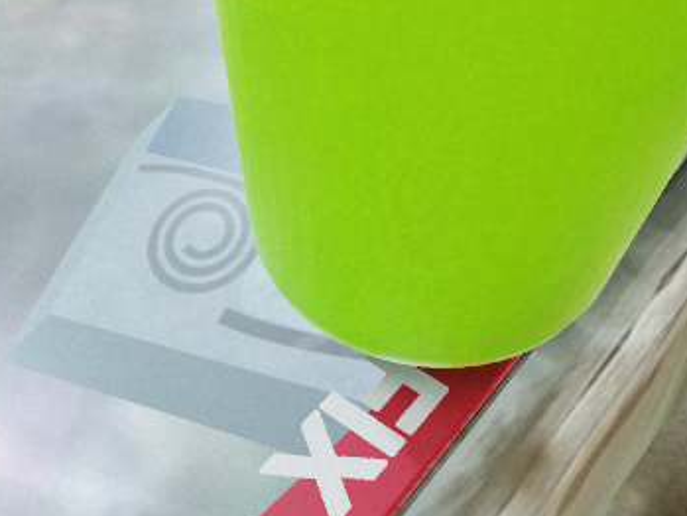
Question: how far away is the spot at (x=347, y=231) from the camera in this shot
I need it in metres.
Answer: 0.176 metres or so.

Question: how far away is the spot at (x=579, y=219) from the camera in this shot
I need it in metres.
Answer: 0.169 metres or so.

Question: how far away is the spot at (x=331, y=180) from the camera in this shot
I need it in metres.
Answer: 0.167 metres or so.

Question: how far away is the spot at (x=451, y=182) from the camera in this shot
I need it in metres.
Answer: 0.156 metres or so.

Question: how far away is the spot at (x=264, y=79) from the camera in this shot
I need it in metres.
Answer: 0.161 metres or so.

